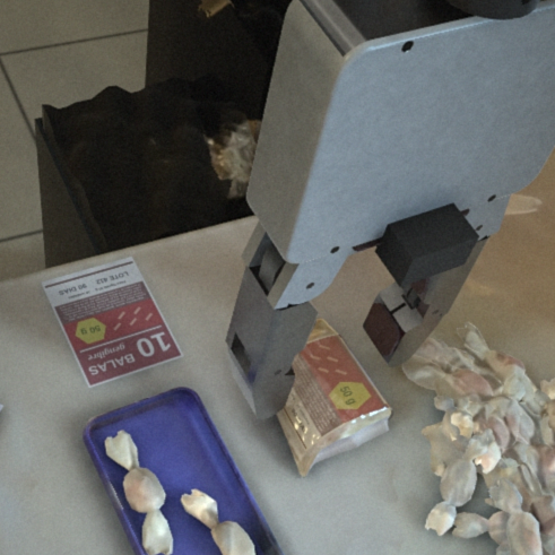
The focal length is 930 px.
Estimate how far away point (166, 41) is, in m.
1.571
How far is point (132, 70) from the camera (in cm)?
191.9
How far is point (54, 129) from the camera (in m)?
1.264
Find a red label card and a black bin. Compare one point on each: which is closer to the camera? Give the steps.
Red label card: pixel (98, 304), depth ≈ 63.8 cm
Black bin: pixel (70, 225), depth ≈ 128.9 cm
Depths: 63.8 < 128.9
Closer to the camera: red label card
